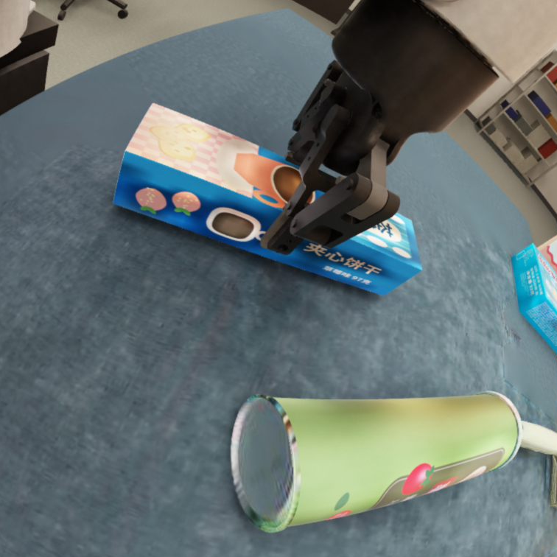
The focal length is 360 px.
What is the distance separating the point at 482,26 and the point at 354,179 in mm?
84

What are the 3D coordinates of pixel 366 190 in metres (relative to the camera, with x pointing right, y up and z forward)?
(0.037, 0.037, 0.145)

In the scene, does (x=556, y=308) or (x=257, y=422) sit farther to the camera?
(x=556, y=308)

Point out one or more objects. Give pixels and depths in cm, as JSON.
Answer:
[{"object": "green chips can", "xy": [371, 449], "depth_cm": 15.5}]

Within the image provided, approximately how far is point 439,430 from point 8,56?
445 millimetres

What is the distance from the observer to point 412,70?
12.4 centimetres

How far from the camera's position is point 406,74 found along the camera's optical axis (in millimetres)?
126

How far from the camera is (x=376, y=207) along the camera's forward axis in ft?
0.49

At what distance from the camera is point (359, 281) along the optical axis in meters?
0.28

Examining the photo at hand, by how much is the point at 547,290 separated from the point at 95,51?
6.185ft

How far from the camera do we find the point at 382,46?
0.407 feet

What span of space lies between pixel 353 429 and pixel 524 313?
1.564 feet

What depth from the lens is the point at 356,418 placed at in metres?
0.17

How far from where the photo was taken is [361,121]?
15.7cm

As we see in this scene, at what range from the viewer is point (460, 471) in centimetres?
18.6

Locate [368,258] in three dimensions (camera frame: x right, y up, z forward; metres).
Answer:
(0.064, 0.014, 0.253)

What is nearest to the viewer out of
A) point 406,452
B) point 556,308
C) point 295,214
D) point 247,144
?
point 406,452

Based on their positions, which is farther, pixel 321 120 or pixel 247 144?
pixel 247 144
